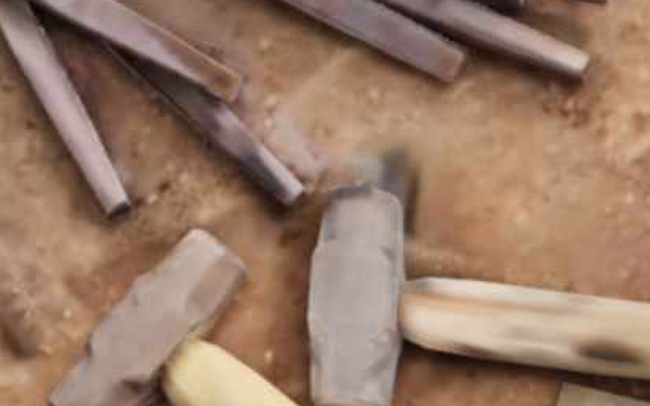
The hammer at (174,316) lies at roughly 140 cm from the camera.
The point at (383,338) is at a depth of 138 cm.
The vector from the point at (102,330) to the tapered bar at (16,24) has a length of 17 cm.
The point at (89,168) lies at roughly 145 cm from the camera.
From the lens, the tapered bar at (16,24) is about 147 cm away.
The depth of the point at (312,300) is 139 cm.
